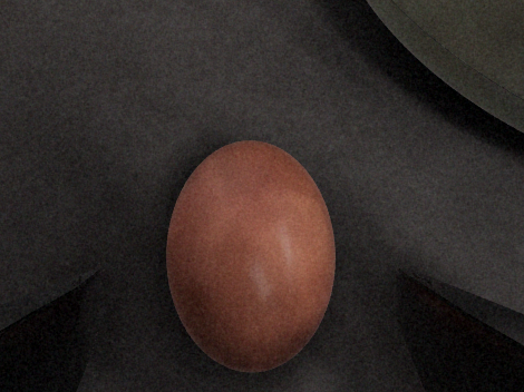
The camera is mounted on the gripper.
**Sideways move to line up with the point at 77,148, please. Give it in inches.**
2.2 inches left to line up with the point at 77,148.

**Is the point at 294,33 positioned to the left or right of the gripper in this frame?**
Right, I think.

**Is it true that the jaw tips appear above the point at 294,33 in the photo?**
No.

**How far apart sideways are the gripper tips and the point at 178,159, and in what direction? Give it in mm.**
Should be 23 millimeters left.

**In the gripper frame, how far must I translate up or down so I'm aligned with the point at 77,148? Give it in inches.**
The up/down offset of the point at 77,148 from the tool axis, in gripper coordinates, is 1.0 inches up.

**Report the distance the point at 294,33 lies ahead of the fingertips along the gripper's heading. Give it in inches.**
3.3 inches.

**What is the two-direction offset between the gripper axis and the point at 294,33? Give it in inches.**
Aligning the claw with the point at 294,33 in the end effector's frame takes 0.7 inches right and 2.5 inches up.

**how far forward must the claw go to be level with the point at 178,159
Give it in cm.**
Looks like 5.0 centimeters.

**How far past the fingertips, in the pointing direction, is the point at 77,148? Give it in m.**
Approx. 0.053 meters.

